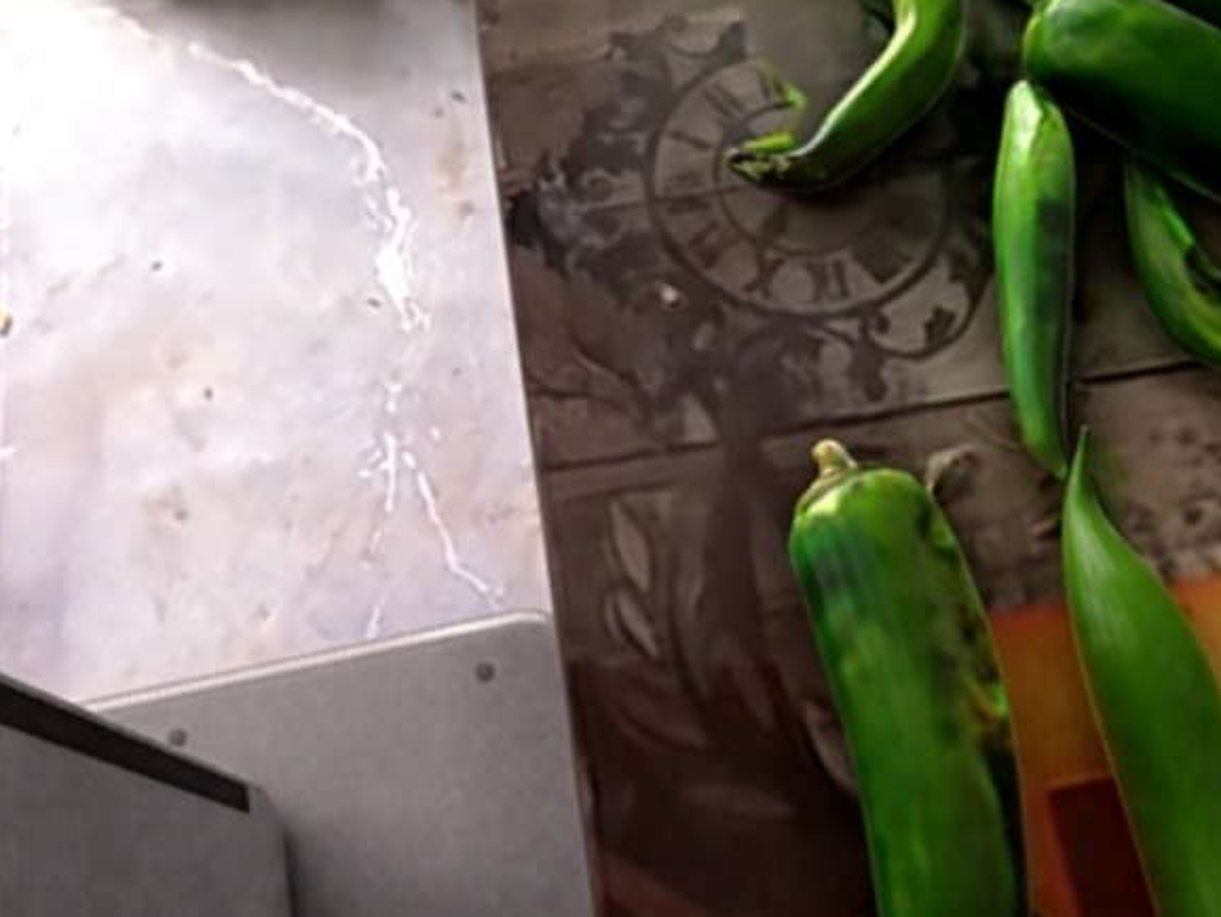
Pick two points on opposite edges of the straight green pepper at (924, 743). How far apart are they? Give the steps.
Actual span ≈ 2.8 cm
Edges: (851, 761), (1013, 722)
Span in the image = √((1013 - 851)² + (761 - 722)²) = 167 px
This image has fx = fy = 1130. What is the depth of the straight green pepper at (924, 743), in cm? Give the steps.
Depth = focal length · actual span / span in the image = 1130 · 2.8 / 167 = 18.9 cm
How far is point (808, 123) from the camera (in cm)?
27.1
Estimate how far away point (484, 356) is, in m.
1.09
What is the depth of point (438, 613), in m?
1.00
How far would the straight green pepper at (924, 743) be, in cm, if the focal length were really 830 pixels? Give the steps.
Depth = focal length · actual span / span in the image = 830 · 2.8 / 167 = 13.9 cm
